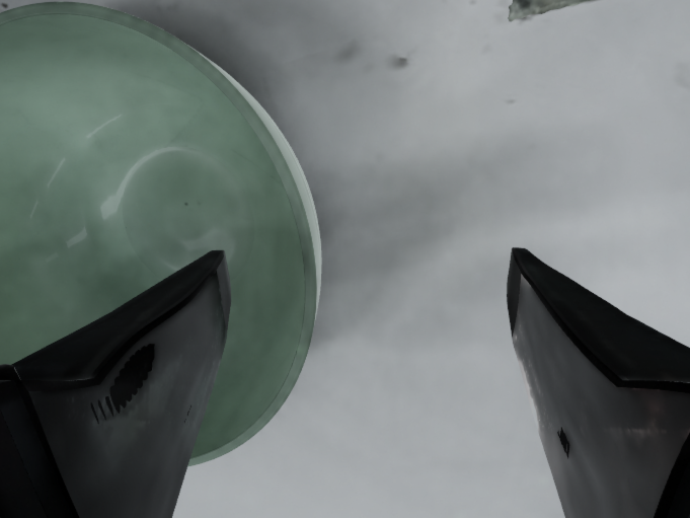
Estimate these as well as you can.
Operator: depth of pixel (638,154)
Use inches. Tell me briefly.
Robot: Depth: 6.7 in.
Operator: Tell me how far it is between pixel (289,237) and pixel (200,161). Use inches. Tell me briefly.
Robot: That's roughly 1.6 in.
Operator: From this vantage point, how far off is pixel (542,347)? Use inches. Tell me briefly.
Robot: Somewhere near 4.1 in.
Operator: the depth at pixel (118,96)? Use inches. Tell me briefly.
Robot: It's 7.8 in away.
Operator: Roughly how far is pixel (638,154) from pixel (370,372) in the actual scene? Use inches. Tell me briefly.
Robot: It comes to 4.5 in.
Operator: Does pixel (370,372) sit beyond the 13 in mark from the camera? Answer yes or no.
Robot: No
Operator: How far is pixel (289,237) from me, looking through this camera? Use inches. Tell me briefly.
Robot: Close to 7.8 in.
